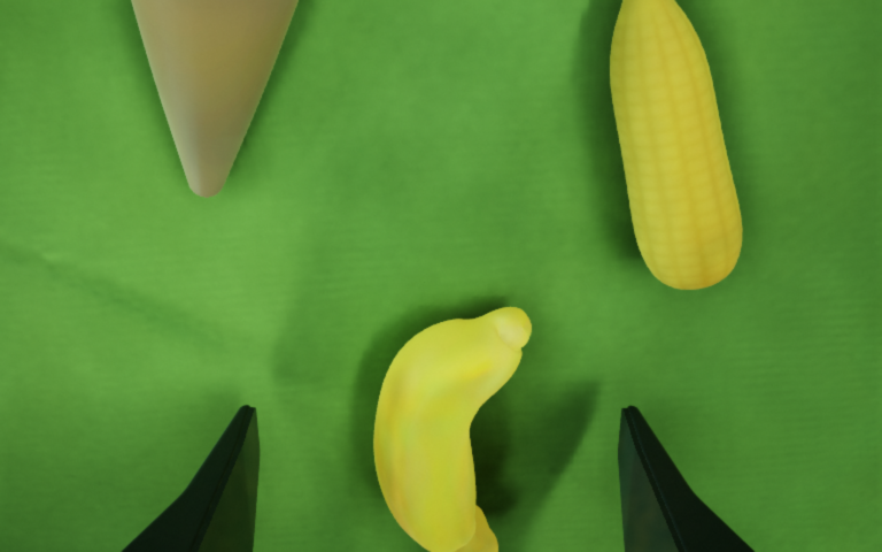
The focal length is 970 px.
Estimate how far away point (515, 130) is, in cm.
17.0
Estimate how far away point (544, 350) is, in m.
0.196
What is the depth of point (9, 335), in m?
0.192
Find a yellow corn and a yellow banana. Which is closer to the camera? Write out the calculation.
Yellow corn: pixel (671, 150), depth ≈ 15.3 cm
Yellow banana: pixel (426, 399), depth ≈ 17.7 cm
Compare the depths: 15.3 < 17.7
Closer: yellow corn
